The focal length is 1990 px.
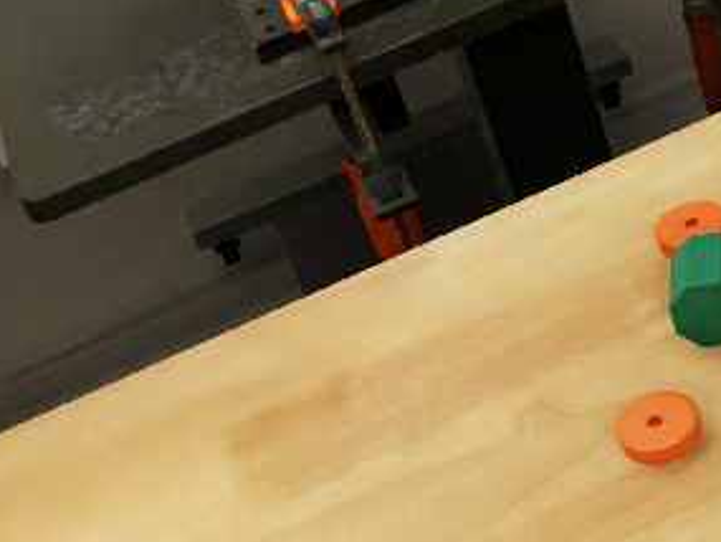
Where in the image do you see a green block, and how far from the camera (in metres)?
(699, 305), 0.891 metres

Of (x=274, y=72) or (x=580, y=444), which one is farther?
(x=274, y=72)

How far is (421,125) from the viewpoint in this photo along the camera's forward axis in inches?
92.96

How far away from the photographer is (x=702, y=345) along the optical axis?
0.905 meters

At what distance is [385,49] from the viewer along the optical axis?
3.649ft

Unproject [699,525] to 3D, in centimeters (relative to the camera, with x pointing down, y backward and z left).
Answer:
(10.6, -82.1, -14.0)

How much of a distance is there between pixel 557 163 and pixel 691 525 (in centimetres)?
44.3

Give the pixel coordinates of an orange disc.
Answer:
[666, 421]

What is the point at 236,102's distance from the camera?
43.99 inches

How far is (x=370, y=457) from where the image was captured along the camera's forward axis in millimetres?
923

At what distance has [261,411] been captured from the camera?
0.975 meters

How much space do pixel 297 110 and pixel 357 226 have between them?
109.3 cm

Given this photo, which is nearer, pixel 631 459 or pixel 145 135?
pixel 631 459

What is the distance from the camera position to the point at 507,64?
118.5cm

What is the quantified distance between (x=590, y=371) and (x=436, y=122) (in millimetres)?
1452

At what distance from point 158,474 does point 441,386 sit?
0.140 metres

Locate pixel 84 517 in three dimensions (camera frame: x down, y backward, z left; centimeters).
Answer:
(11.4, -95.4, 12.7)

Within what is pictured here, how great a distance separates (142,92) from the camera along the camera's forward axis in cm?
116.1
